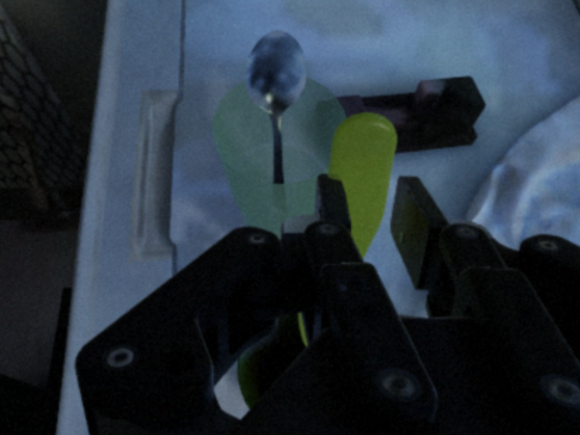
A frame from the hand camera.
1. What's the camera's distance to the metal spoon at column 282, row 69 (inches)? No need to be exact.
About 12 in
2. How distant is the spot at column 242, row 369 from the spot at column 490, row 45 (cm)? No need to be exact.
About 43 cm
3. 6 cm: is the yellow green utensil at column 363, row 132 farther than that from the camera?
Yep
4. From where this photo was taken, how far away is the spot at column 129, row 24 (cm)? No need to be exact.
About 52 cm
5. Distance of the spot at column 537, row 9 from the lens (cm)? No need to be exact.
About 56 cm
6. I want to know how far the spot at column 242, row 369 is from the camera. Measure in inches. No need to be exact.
About 11 in
